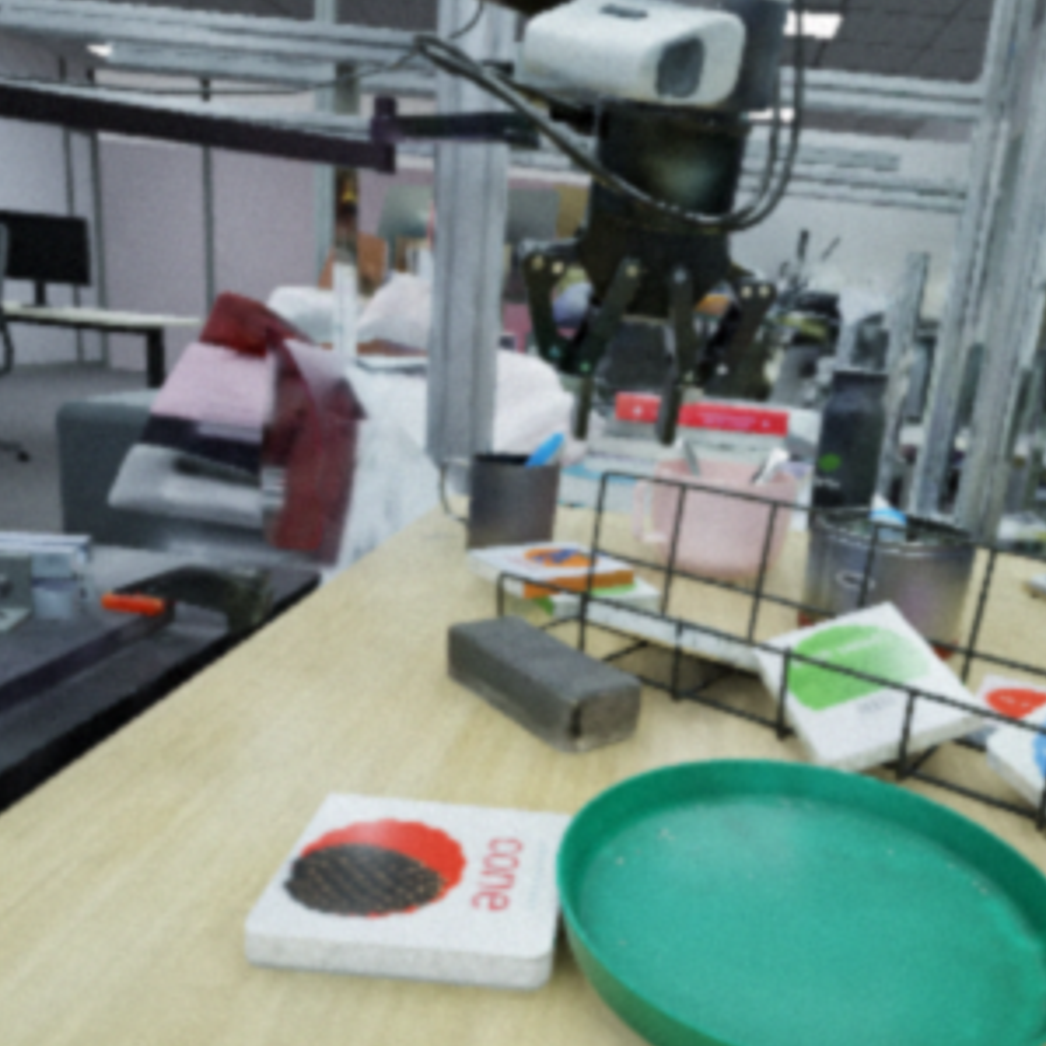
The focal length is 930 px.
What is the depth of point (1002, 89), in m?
1.177
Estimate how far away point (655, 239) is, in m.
0.474
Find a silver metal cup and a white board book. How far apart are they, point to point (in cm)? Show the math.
Silver metal cup: pixel (505, 509), depth ≈ 78.1 cm
White board book: pixel (599, 613), depth ≈ 55.1 cm
Offset across the image ≈ 11.8 cm
Depth offset = 78.1 − 55.1 = 23.0 cm
Total distance = √(offset across the image² + depth offset²) = √(11.8² + 23.0²) = 25.9 cm
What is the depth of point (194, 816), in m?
0.377
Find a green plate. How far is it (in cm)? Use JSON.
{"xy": [785, 904], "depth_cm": 34.8}
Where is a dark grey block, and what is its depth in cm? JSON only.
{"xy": [575, 718], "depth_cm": 45.6}
